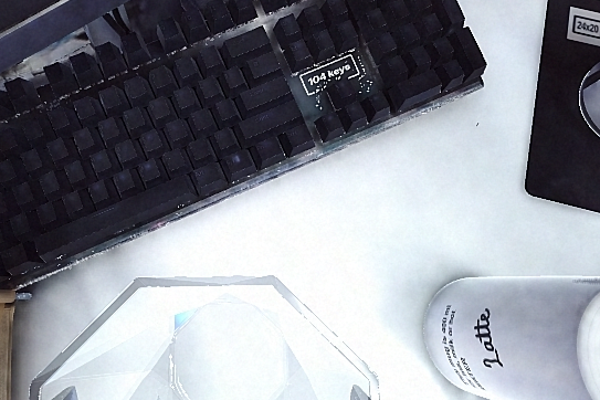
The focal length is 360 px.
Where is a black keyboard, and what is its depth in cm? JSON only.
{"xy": [122, 129], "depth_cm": 25.6}
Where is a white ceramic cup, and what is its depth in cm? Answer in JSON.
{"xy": [536, 347], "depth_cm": 16.9}
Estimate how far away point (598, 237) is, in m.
0.28
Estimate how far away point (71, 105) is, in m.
0.27
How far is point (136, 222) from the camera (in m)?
0.26
